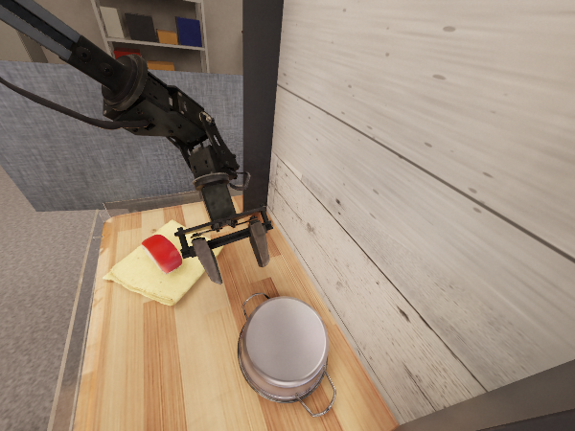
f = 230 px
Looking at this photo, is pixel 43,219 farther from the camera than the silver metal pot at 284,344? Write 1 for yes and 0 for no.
1
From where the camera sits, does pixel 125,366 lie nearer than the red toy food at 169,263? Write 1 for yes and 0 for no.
1
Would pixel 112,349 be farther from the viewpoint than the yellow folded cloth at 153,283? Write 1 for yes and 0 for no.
0
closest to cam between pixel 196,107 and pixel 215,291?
pixel 196,107
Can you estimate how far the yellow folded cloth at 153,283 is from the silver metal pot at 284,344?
173 mm
